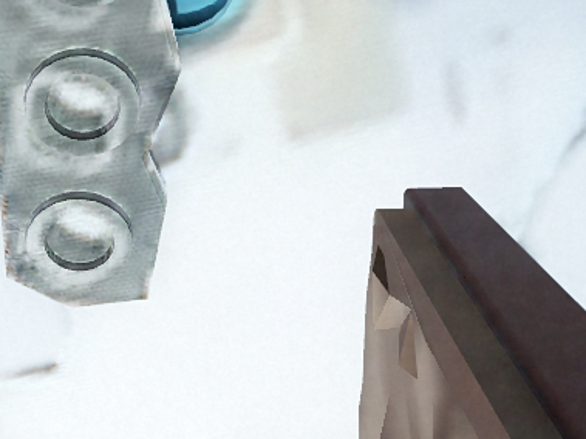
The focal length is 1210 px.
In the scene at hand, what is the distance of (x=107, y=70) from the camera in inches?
3.84

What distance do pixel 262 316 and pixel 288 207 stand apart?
1.3 centimetres

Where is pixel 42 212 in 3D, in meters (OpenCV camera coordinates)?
(-0.022, -0.001, 0.105)

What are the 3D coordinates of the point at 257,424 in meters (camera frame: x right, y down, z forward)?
(-0.004, 0.022, 0.127)

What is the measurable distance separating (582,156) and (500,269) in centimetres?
5.5

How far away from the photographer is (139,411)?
125 millimetres

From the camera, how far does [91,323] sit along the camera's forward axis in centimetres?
11.7

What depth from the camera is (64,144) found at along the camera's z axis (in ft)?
0.332

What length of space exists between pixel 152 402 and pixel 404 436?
0.065m

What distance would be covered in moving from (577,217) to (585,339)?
0.065 meters

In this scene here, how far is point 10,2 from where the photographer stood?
94 millimetres

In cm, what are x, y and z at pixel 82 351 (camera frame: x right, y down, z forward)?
(-2.1, 1.3, 11.9)

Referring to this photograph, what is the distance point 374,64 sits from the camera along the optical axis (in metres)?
0.104

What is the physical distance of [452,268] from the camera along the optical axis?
6.2 cm

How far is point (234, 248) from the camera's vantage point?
0.113 m

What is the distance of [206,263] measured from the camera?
0.114 metres
